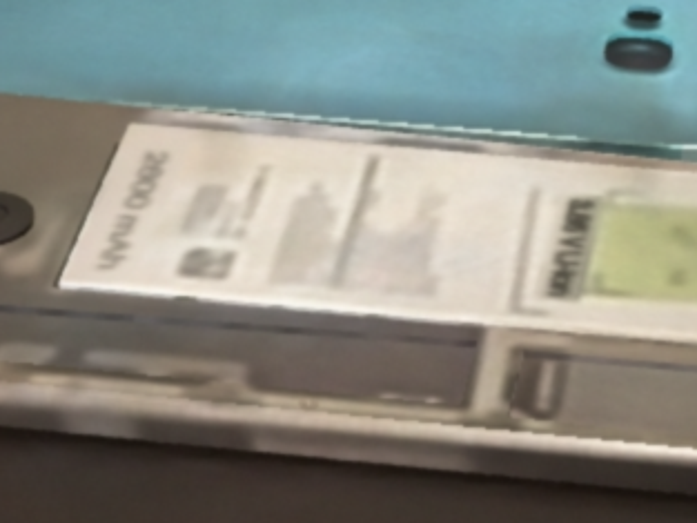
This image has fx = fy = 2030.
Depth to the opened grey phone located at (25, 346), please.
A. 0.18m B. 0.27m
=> B. 0.27m
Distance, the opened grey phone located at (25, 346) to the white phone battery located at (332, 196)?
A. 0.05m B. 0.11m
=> A. 0.05m
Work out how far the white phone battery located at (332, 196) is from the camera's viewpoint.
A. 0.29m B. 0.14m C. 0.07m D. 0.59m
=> A. 0.29m
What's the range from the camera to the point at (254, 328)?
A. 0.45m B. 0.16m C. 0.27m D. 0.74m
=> C. 0.27m
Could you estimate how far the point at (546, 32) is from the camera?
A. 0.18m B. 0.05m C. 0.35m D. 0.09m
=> C. 0.35m
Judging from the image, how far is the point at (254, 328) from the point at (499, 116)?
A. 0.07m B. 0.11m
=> A. 0.07m
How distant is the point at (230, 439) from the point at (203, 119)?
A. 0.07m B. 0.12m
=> A. 0.07m
